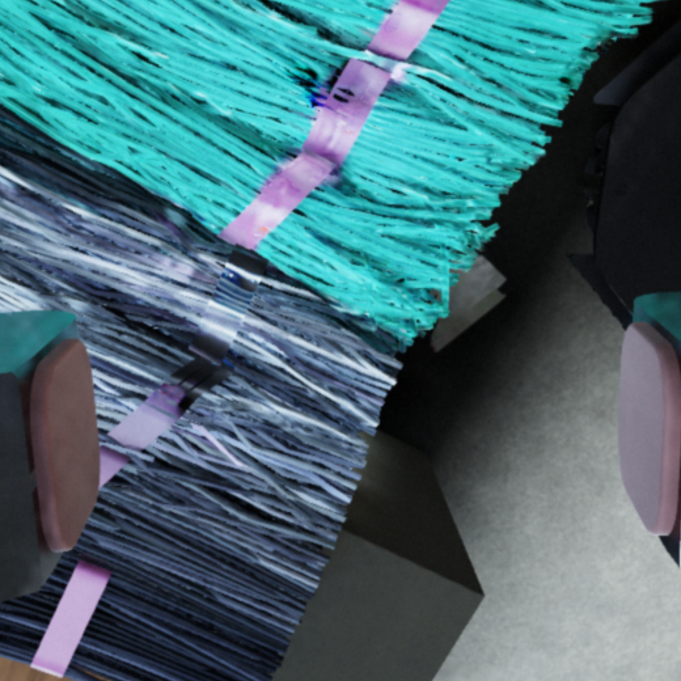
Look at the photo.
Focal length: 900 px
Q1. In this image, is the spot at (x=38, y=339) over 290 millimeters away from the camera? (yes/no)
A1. No.

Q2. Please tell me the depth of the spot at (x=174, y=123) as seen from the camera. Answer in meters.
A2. 0.318 meters.

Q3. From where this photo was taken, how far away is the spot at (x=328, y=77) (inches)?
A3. 12.9 inches.

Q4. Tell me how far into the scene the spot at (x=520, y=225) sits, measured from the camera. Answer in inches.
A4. 48.5 inches.

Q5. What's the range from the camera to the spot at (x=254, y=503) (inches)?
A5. 14.3 inches.

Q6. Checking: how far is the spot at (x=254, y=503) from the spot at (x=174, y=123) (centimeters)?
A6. 15.2 centimeters.

